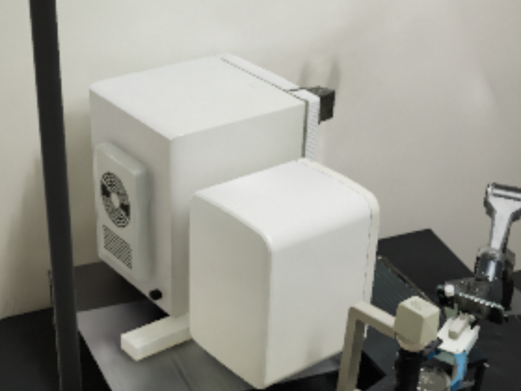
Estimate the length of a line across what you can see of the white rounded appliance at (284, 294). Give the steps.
Actual size ≈ 45.0 cm
Edges: (284, 164), (284, 379)
Apparent size = 379 - 164 = 215 px
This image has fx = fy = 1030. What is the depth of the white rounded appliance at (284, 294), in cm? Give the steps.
Distance from the camera = focal length · actual size / apparent size = 1030 · 45.0 / 215 = 215.6 cm
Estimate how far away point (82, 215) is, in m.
2.534
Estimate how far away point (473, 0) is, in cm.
270.4
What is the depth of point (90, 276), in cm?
248.9
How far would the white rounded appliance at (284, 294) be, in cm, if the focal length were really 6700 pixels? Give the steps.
Distance from the camera = focal length · actual size / apparent size = 6700 · 45.0 / 215 = 1402.3 cm
